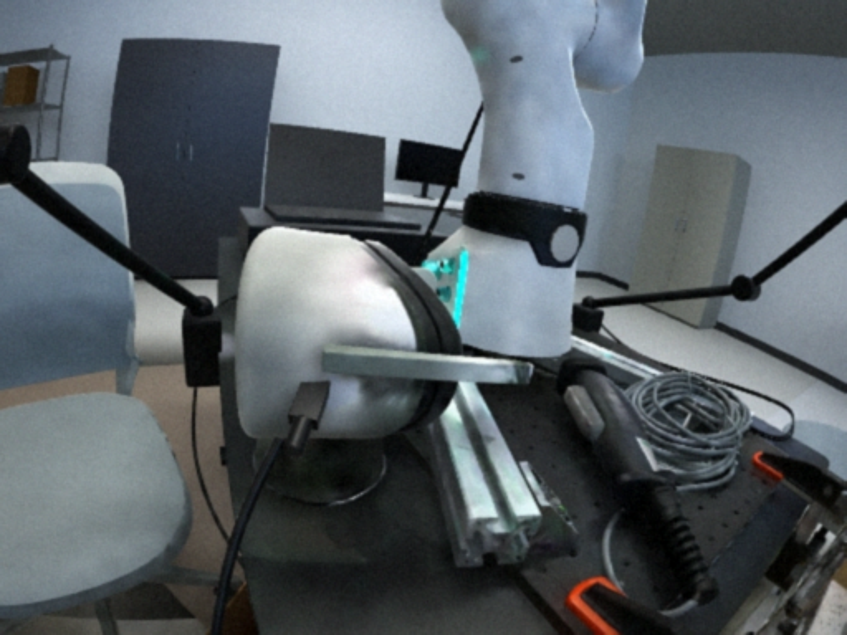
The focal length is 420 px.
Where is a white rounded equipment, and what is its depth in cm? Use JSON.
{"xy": [311, 338], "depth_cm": 15.9}
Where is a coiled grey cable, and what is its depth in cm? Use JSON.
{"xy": [646, 397], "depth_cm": 36.2}
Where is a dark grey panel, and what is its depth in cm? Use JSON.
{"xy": [348, 181], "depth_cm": 109.1}
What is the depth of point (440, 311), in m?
0.177
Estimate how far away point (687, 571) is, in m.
0.166
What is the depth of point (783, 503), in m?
0.263
